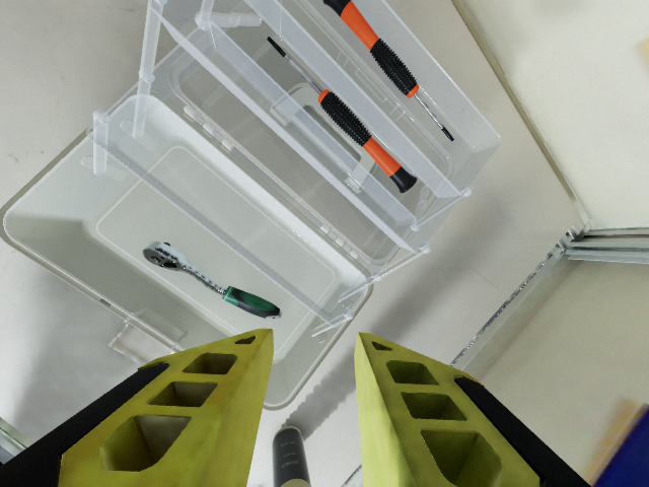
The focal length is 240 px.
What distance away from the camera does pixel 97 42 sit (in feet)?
0.802

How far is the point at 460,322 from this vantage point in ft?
1.145

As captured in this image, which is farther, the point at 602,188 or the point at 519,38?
the point at 602,188

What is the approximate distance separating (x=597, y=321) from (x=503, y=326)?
116 millimetres

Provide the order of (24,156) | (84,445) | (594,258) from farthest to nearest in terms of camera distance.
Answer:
(594,258), (24,156), (84,445)

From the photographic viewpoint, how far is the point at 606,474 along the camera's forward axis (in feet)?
0.756

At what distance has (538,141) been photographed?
15.17 inches

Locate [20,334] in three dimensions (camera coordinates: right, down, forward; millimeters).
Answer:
(-292, 87, 232)

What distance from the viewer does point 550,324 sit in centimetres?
37.4

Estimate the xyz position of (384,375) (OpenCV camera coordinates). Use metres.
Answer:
(0.015, 0.033, 0.060)

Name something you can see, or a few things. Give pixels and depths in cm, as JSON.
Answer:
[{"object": "small black bottle", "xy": [294, 475], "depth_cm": 22.8}, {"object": "ratchet wrench", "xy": [171, 259], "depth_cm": 23.9}, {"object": "orange black screwdriver", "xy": [349, 14], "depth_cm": 17.5}]

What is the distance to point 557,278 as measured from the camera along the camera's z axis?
1.404ft

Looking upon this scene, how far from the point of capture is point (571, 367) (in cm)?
31.3

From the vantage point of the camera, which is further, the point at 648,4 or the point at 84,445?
the point at 648,4

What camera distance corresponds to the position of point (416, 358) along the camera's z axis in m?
0.069

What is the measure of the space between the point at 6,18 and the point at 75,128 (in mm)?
111

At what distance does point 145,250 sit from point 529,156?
533 mm

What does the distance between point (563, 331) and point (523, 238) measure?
143mm
